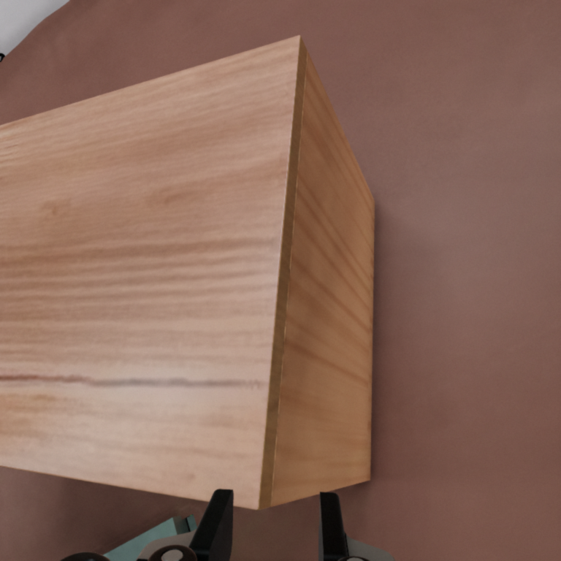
Operator: How far is the surface at x=540, y=407 from me, looking through this camera? Roughly is fine. Use a full sentence.
Robot: The depth of the surface at x=540, y=407 is 33 cm.
Operator: The surface at x=424, y=359 and the surface at x=483, y=46: which one is nearer to the camera? Use a full sentence.
Robot: Of the two, the surface at x=424, y=359 and the surface at x=483, y=46, the one nearest the camera is the surface at x=424, y=359.
Operator: I need to know which is nearer the camera, the surface at x=182, y=375 or the surface at x=34, y=178. Use a full sentence.
Robot: Measured from the camera, the closer of the surface at x=182, y=375 and the surface at x=34, y=178 is the surface at x=182, y=375.
Operator: If I'm looking through this camera, how far away is the surface at x=505, y=463? Roughly is fine. Use a full sentence.
Robot: The surface at x=505, y=463 appears at a camera distance of 33 cm.
Operator: Looking at this photo, what's the depth of the surface at x=8, y=245? Roughly is fine. Use a full sentence.
Robot: Seen from the camera, the surface at x=8, y=245 lies at a depth of 31 cm.
Operator: Between the surface at x=8, y=245 and the surface at x=424, y=359, how far is it? Roughly is fine. Use a full sentence.
Robot: A straight line from the surface at x=424, y=359 to the surface at x=8, y=245 would be 33 cm long.
